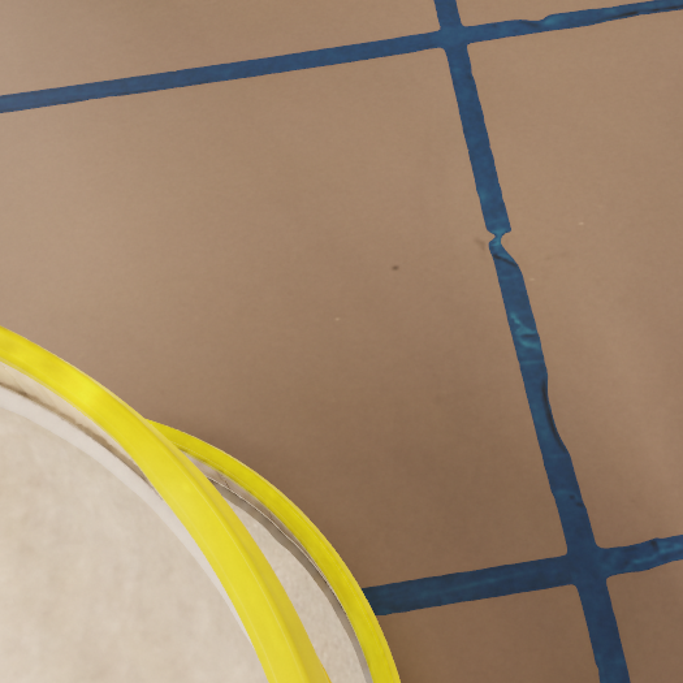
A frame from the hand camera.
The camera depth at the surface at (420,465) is 36 centimetres.
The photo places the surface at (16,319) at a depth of 40 centimetres.
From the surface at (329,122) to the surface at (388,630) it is 21 centimetres.
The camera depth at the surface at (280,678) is 13 centimetres.
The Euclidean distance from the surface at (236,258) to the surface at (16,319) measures 9 centimetres.
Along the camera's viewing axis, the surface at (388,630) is 33 centimetres out.
